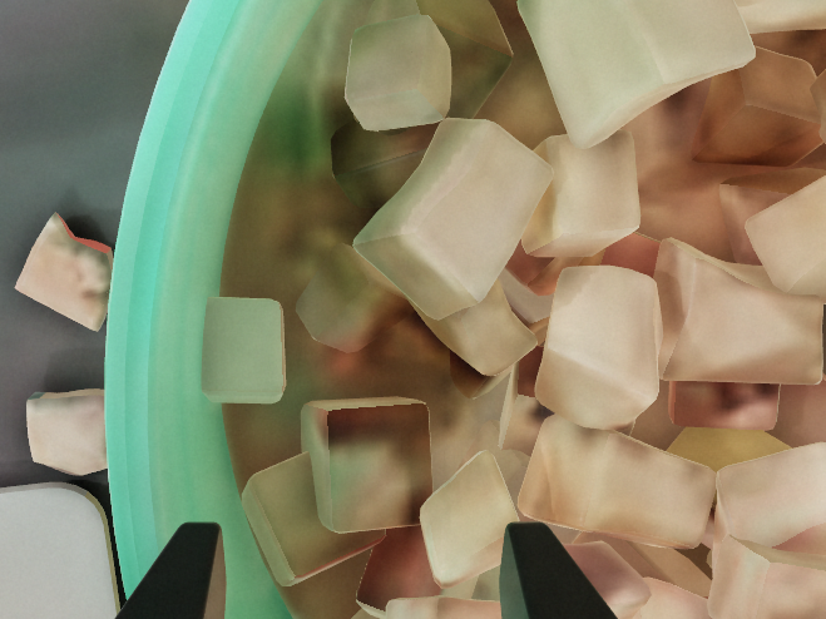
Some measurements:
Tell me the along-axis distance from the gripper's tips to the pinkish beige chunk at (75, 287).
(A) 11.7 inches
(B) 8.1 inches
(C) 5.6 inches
(C)
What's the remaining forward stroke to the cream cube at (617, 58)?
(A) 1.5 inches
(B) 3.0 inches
(B)
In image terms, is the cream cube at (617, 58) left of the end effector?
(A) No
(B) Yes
(A)
